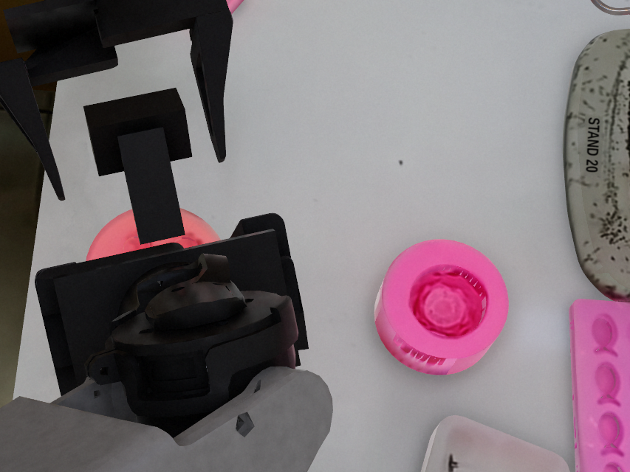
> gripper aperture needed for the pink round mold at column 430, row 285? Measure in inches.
around 2.9 inches
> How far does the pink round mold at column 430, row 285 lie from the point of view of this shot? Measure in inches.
around 27.2 inches
